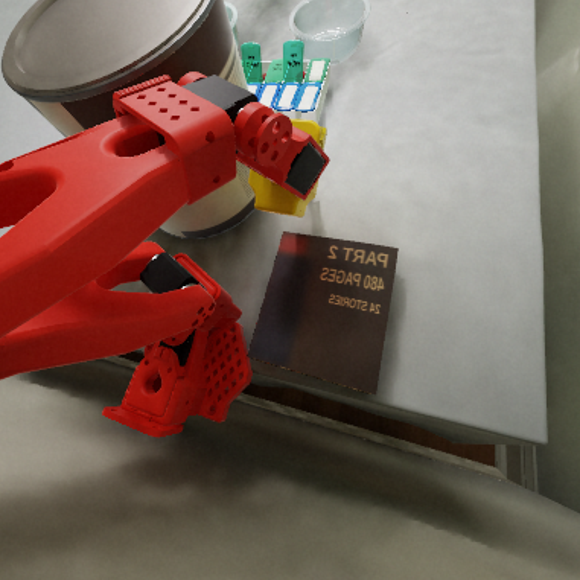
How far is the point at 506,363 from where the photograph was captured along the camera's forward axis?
0.884ft

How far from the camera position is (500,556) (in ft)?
0.982

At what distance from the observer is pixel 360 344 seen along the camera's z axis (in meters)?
0.257

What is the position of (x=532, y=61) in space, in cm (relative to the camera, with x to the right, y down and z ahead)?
(27.7, -27.1, 35.8)

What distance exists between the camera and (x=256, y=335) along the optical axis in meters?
0.268

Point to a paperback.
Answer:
(312, 323)

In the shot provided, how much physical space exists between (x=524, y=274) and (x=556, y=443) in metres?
0.647

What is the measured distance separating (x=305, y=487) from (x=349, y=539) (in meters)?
0.088

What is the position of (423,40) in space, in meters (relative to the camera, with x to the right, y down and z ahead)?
(0.173, -0.336, 0.389)

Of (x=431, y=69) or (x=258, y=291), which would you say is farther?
(x=431, y=69)

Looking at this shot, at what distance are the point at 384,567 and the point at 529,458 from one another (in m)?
0.782

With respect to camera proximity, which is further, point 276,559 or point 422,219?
point 422,219

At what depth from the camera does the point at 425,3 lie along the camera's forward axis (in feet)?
1.353

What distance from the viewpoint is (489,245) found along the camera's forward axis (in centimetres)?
29.9

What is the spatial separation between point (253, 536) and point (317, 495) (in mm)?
126

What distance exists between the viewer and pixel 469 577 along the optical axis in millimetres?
239

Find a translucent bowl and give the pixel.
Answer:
[325,26]

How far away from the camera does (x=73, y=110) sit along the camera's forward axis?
16.9 cm

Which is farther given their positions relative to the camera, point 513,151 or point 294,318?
point 513,151
